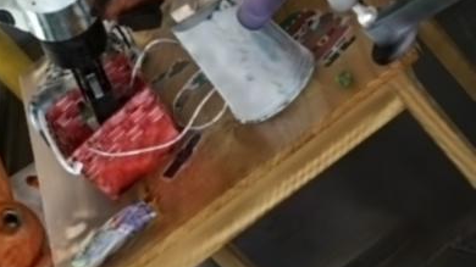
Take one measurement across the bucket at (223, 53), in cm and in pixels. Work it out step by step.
Actual size ≈ 14.7 cm
Opposite edges: (198, 12), (290, 102)
Size in pixels = √((290 − 198)² + (102 − 12)²) = 129 px
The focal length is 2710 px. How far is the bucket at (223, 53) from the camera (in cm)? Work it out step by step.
Depth = focal length × actual size / size in pixels = 2710 × 14.7 / 129 = 308.8 cm
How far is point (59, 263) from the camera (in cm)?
316.2
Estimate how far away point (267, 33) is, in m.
3.025
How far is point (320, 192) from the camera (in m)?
3.951
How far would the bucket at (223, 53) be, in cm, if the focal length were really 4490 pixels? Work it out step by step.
Depth = focal length × actual size / size in pixels = 4490 × 14.7 / 129 = 511.7 cm
